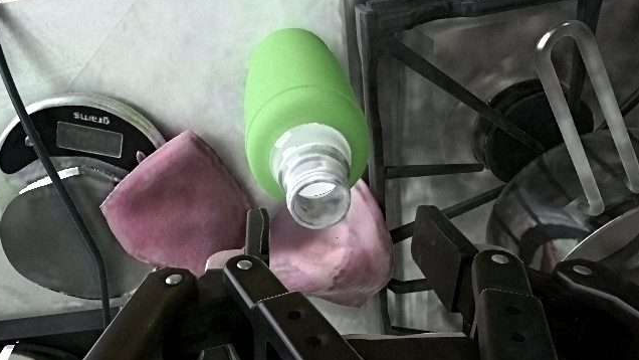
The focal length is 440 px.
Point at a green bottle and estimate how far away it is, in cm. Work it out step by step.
Position in the image: (306, 93)
Endpoints: (245, 128), (368, 128)
Size in the image = 368 - 245 = 123 px
Actual size ≈ 6.3 cm
Distance = focal length · actual size / size in the image = 440 · 6.3 / 123 = 22.5 cm
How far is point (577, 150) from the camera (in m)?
0.23
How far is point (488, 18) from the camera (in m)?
0.36
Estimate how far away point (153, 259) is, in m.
0.37
